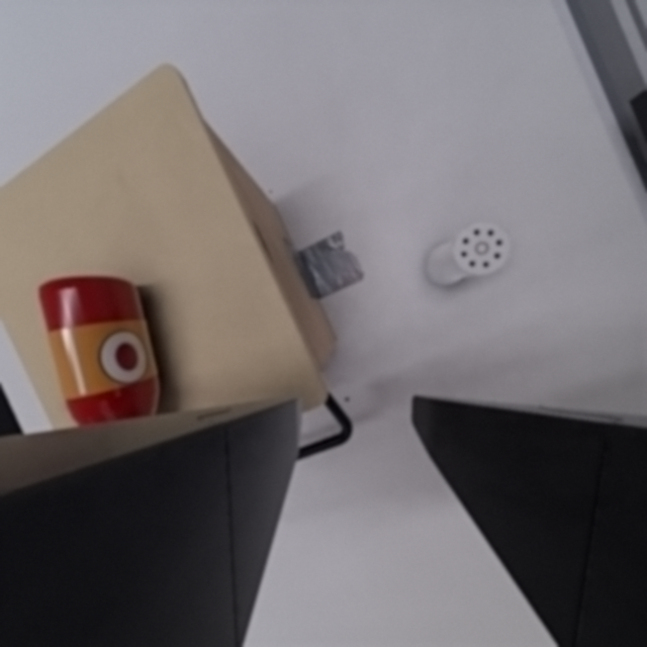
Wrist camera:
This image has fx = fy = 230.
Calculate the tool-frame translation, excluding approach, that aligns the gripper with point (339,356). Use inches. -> 0.1 in right / 0.5 in down.
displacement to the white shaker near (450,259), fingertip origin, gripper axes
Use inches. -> 2.5 in right / 2.4 in up / 2.4 in forward.
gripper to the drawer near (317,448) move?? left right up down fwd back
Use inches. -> 0.6 in left / 2.5 in down / 2.7 in forward.
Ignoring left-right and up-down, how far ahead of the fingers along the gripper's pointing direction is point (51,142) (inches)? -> ~6.5 in.
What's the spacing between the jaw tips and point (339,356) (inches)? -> ~4.7 in.
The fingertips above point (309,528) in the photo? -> Yes.
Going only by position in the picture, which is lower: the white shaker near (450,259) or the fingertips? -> The fingertips.
